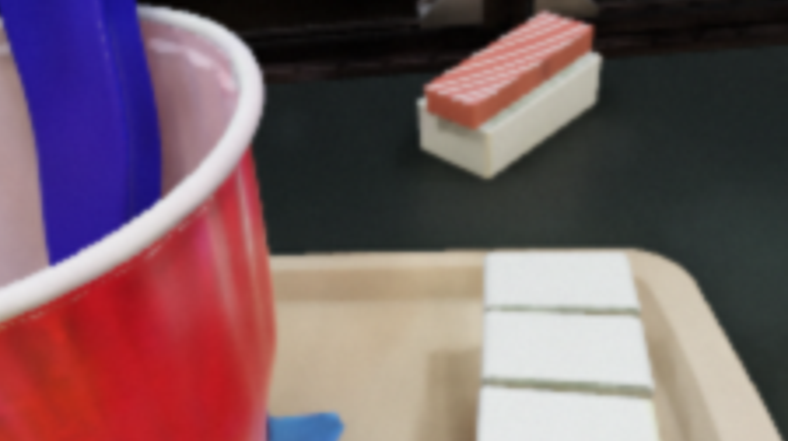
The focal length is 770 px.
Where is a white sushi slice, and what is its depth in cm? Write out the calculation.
Location: (604, 369)
Endpoints: (483, 350), (647, 357)
Size in the image = sqrt((647 - 483)**2 + (357 - 350)**2) = 164 px
True size ~ 3.6 cm
Depth = focal length * true size / size in the image = 770 * 3.6 / 164 = 16.9 cm
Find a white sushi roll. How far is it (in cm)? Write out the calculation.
Location: (572, 281)
Endpoints: (483, 285), (633, 285)
Size in the image = 633 - 483 = 150 px
True size ~ 3.7 cm
Depth = focal length * true size / size in the image = 770 * 3.7 / 150 = 19.0 cm
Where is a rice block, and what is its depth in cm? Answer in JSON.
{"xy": [464, 152], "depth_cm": 29.4}
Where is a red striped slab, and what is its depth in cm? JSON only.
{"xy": [467, 96], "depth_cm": 27.7}
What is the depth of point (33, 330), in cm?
10.2
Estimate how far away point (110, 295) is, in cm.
10.6
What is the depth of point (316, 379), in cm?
22.4
